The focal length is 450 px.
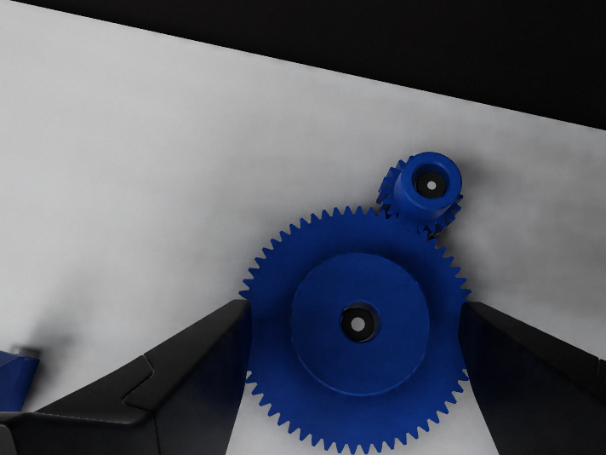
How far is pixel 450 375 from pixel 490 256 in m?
0.038

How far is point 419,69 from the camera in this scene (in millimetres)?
150

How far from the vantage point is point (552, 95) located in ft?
0.482

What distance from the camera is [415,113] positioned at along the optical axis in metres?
0.139

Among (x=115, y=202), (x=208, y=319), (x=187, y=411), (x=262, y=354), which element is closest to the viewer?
(x=187, y=411)

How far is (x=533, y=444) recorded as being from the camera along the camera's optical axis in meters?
0.075

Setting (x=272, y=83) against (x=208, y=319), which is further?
(x=272, y=83)

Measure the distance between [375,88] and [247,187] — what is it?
5.1 cm

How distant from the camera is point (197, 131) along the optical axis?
0.139m

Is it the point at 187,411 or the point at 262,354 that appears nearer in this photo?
the point at 187,411

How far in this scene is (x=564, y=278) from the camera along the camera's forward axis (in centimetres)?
12.6

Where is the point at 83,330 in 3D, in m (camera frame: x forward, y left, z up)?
(0.125, 0.060, -0.028)

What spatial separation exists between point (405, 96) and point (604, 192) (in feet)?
0.217

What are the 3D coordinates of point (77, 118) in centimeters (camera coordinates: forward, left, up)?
(14.1, 6.8, 3.3)

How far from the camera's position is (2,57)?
0.147 m

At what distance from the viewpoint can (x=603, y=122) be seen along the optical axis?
144 millimetres

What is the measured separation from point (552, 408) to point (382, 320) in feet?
0.134
